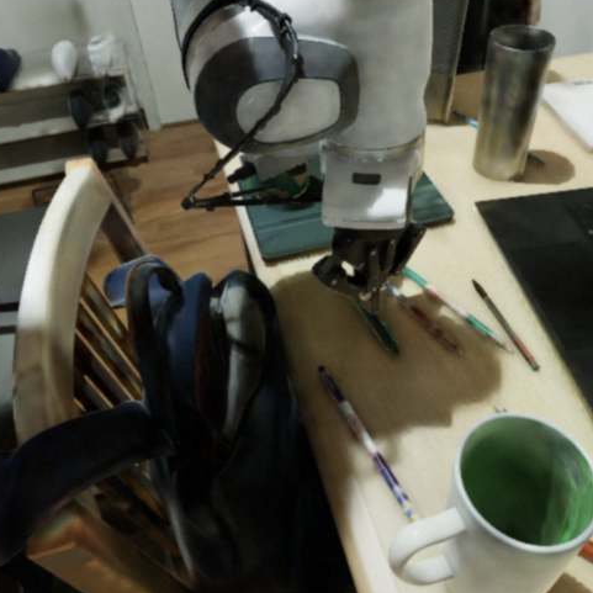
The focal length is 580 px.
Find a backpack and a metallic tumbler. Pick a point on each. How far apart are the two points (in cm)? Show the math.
Backpack: at (206, 409), depth ≈ 52.2 cm
Metallic tumbler: at (528, 58), depth ≈ 68.5 cm
Gap in the image plane ≈ 50.3 cm
Depth gap = 68.5 − 52.2 = 16.3 cm
Straight-line distance = √(gap in the image plane² + depth gap²) = √(50.3² + 16.3²) = 52.9 cm
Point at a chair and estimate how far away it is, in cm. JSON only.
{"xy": [62, 308], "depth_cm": 55.6}
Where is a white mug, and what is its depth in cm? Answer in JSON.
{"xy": [531, 466], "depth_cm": 39.6}
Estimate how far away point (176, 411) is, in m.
0.47
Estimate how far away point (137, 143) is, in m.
2.21
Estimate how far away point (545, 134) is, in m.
0.90
